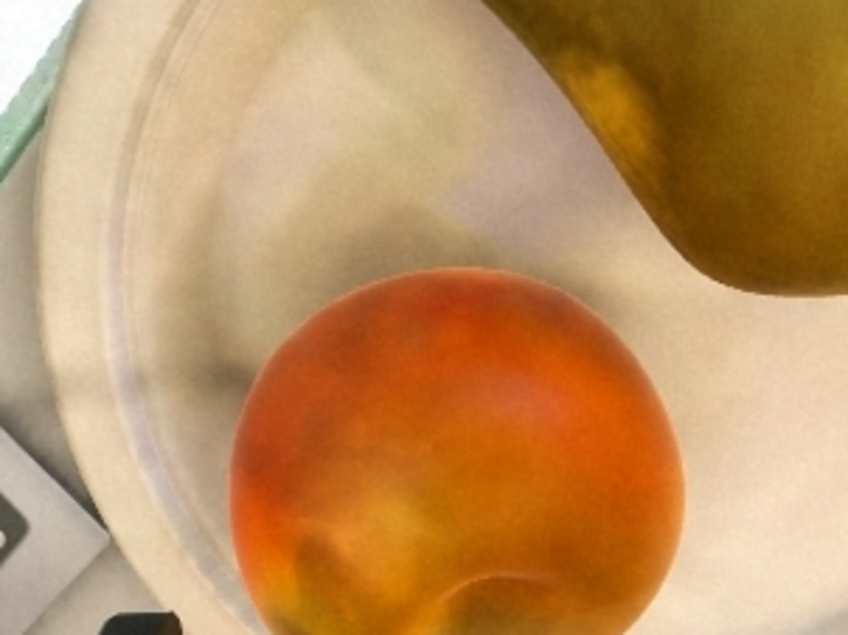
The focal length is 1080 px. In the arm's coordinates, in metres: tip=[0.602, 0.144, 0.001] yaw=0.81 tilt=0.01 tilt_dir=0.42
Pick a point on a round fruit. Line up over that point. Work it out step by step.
Round fruit: pixel (439, 493)
Spot straight below the gripper: (569, 513)
Gap right in the image ≈ -0.018 m
Gap up in the image ≈ 0.005 m
Image right, in the arm's axes = (cos(yaw), sin(yaw)) = (cos(0.81), sin(0.81)) = (0.689, 0.724)
Image up, in the arm's axes = (-sin(yaw), cos(yaw)) = (-0.724, 0.689)
Move = gap right × image right + gap up × image up = -0.018 × (0.689, 0.724) + 0.005 × (-0.724, 0.689) = (-0.016, -0.010) m
New position = tip + move = (0.602, 0.144) + (-0.016, -0.010) = (0.586, 0.134) m
Distance to move = √((-0.016)² + (-0.010)²) = 0.019 m
Already lined up (within 0.02 m)? 0.019 < 0.02, so yes
